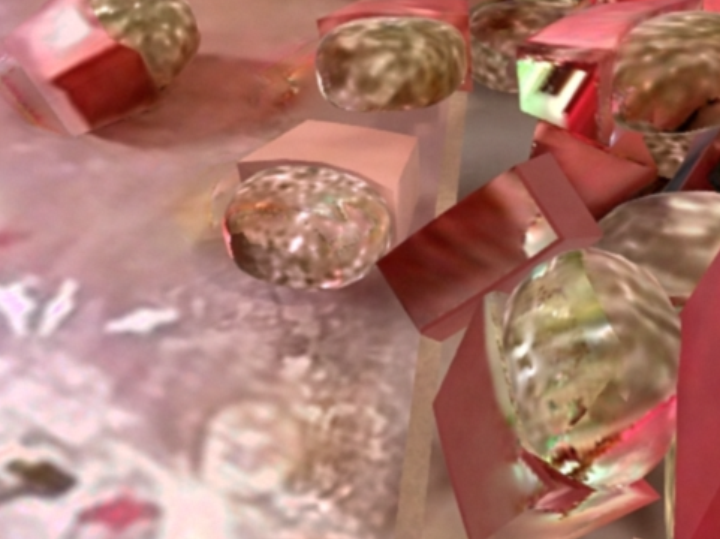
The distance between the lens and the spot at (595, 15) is 0.353 metres.
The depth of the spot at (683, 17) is 0.329 metres.
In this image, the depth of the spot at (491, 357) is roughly 0.254 metres.
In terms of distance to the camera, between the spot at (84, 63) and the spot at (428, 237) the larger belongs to the spot at (84, 63).
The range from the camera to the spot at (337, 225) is 0.331 metres.
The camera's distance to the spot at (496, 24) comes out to 0.432 metres.
